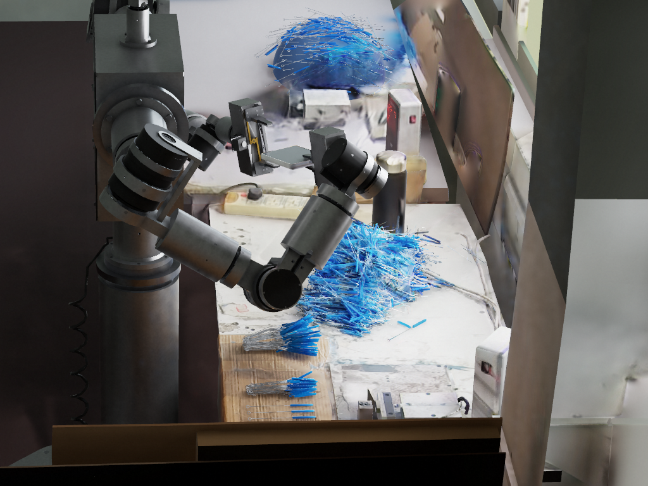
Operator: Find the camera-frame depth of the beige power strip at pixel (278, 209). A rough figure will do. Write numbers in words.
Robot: five hundred eight centimetres
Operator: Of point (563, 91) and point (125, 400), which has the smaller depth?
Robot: point (563, 91)
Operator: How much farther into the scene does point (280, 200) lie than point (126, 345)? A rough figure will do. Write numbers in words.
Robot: seventy-five centimetres
